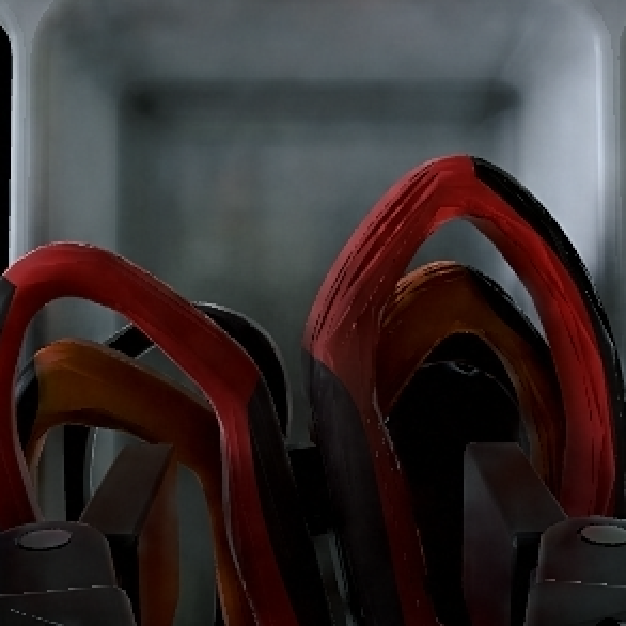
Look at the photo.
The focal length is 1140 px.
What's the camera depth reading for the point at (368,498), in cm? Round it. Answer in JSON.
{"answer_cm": 15}
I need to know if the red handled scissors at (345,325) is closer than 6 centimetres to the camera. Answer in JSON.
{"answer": false}
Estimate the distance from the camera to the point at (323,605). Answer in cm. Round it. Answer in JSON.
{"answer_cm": 15}
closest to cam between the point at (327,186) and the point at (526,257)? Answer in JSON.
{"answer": "point at (526,257)"}
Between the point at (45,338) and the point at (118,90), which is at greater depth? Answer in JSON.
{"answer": "point at (118,90)"}
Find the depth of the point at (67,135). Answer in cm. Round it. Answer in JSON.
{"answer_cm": 19}
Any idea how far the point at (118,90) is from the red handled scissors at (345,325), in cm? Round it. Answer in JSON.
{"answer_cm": 9}
